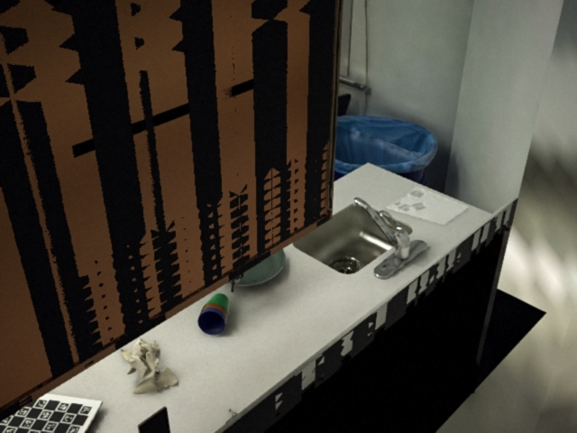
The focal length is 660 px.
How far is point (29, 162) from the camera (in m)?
0.849
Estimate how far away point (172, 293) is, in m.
1.139
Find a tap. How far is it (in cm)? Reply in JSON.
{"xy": [388, 233], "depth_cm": 211.6}
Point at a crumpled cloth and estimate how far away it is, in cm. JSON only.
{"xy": [140, 361], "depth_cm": 164.9}
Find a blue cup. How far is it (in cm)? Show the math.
Location: (207, 320)
Opposite edges: (198, 318), (225, 324)
Apparent size = sqrt((225 - 198)**2 + (324 - 318)**2) = 28 px
Physical size ~ 7.7 cm
Distance from the camera = focal length * physical size / apparent size = 660 * 7.7 / 28 = 181.5 cm
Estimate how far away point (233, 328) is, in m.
1.856
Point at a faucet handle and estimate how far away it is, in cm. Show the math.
Location: (402, 242)
Opposite edges: (387, 212), (406, 248)
Apparent size = sqrt((406 - 387)**2 + (248 - 212)**2) = 41 px
Physical size ~ 12.9 cm
Distance from the camera = focal length * physical size / apparent size = 660 * 12.9 / 41 = 207.7 cm
